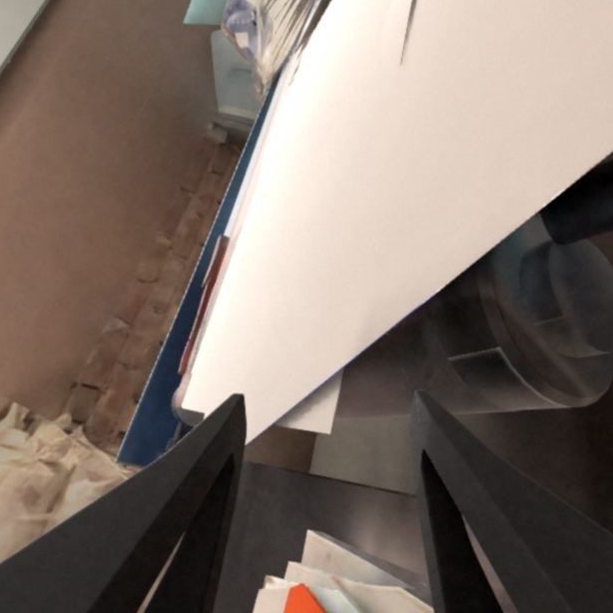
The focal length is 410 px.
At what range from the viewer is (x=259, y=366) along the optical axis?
22.0 cm

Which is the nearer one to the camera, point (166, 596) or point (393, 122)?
point (166, 596)

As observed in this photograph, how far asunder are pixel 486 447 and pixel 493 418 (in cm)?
108.4

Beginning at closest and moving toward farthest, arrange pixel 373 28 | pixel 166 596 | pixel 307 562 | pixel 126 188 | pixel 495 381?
pixel 166 596 → pixel 495 381 → pixel 373 28 → pixel 307 562 → pixel 126 188

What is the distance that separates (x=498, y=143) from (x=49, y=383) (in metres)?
1.687

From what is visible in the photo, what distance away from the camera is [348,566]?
279 mm

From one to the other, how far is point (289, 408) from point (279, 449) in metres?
1.687

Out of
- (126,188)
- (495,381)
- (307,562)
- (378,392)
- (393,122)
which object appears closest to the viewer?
(495,381)

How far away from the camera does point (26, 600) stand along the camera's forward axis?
0.047 metres

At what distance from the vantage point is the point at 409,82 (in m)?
0.169

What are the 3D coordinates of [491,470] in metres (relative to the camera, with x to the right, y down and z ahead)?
(0.031, 0.027, 0.068)

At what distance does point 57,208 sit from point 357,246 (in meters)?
1.816

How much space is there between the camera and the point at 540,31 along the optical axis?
0.101m

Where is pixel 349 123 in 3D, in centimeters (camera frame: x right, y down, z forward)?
(2.5, -10.4, 22.8)

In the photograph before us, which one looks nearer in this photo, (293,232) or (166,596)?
(166,596)

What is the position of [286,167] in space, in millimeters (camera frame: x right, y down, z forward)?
(-18, -122, 357)

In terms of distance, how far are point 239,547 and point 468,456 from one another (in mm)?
779

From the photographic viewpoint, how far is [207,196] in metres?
1.926

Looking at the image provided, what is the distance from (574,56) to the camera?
3.44 inches

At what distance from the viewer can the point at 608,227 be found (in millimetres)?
124

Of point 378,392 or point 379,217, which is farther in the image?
point 378,392

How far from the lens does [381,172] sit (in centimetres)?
16.2

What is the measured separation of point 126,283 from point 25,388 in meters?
0.498
